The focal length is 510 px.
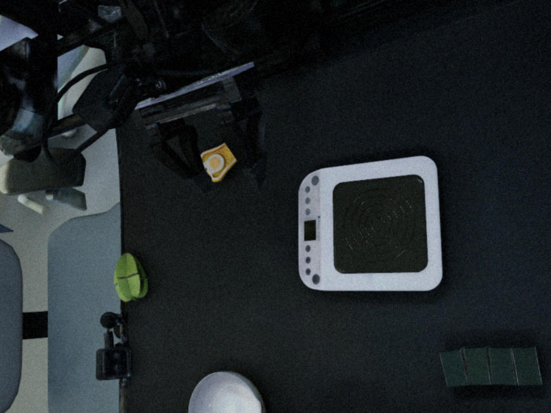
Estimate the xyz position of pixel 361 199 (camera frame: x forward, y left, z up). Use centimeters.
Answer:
(62.0, -10.4, 0.9)

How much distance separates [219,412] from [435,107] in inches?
19.46

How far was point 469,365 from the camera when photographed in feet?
1.743

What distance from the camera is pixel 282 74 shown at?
0.746m

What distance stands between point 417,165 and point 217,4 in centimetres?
33.1

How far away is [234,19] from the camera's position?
0.651 m

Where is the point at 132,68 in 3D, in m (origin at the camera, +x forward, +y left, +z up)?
(0.451, 0.126, 0.121)

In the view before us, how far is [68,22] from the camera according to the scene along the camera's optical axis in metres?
1.051

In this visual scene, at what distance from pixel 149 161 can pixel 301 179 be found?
28.5 cm

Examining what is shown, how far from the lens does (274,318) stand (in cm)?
69.1

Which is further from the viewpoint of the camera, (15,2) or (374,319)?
(15,2)

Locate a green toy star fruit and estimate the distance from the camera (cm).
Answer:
(134, 284), 78.0 cm

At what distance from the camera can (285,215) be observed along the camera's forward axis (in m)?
0.706

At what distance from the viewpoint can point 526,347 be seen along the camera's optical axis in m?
0.509

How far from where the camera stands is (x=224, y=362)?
2.357ft

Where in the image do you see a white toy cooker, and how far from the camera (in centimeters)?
(402, 241), 58.8 centimeters

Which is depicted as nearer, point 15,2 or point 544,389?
point 544,389

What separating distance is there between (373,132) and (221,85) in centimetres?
24.4

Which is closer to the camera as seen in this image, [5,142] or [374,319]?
[374,319]
